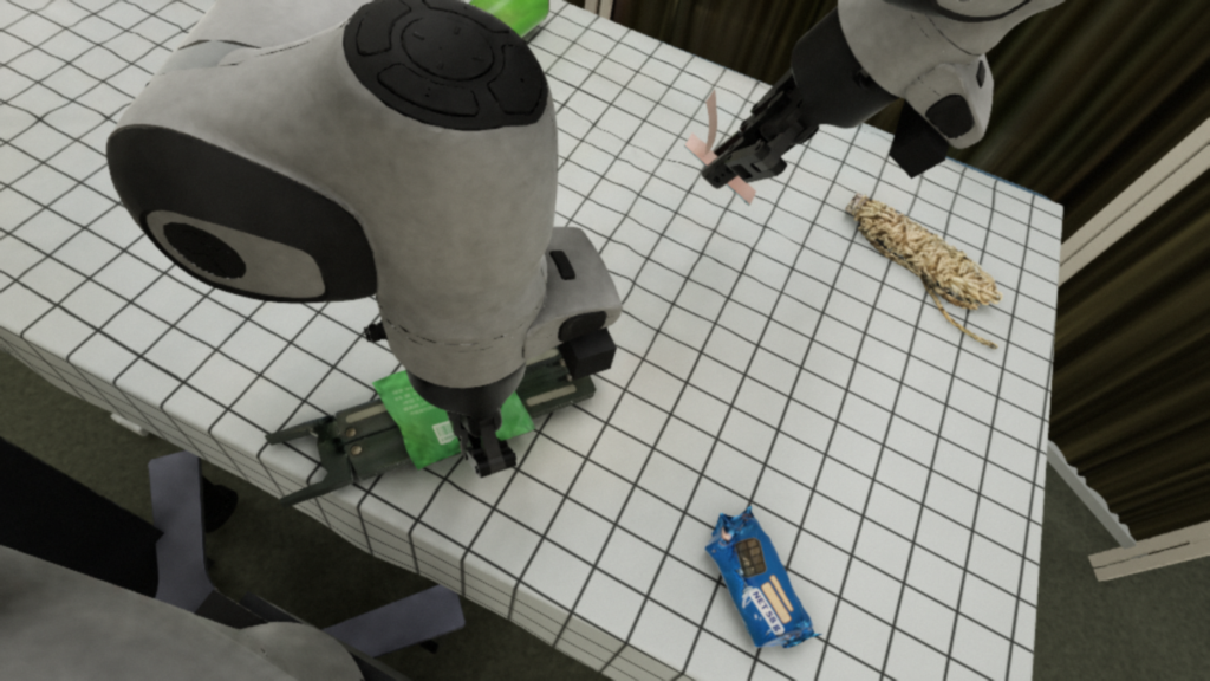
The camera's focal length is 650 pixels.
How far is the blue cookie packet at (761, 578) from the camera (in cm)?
49.8
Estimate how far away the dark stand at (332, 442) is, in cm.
54.2
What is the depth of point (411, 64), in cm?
21.8
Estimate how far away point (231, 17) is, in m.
0.267
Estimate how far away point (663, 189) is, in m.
0.730
